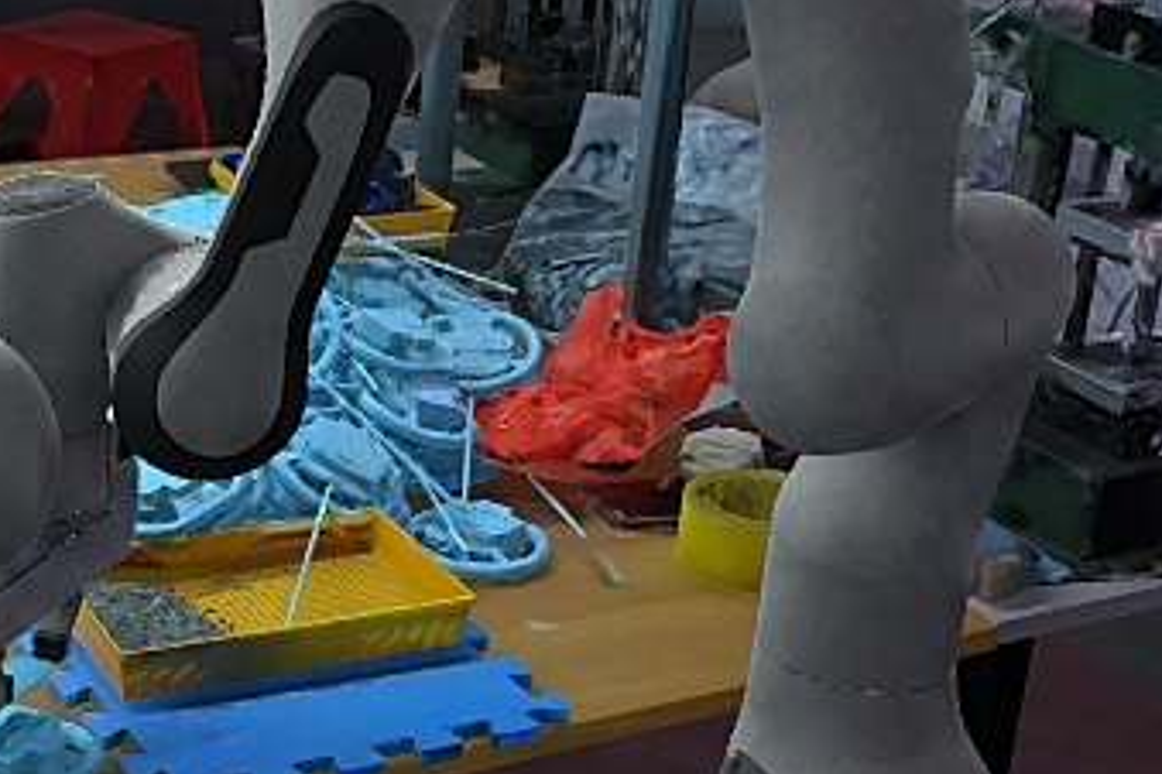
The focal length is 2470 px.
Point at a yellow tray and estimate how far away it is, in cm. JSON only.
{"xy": [368, 556], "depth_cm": 172.0}
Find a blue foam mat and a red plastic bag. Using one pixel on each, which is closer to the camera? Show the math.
Blue foam mat: at (193, 741), depth ~ 147.3 cm
Red plastic bag: at (615, 422), depth ~ 184.8 cm
Depths: 147.3 < 184.8
Closer to the camera: blue foam mat
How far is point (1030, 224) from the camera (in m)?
1.307
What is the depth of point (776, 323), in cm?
119.6
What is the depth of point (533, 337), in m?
1.938
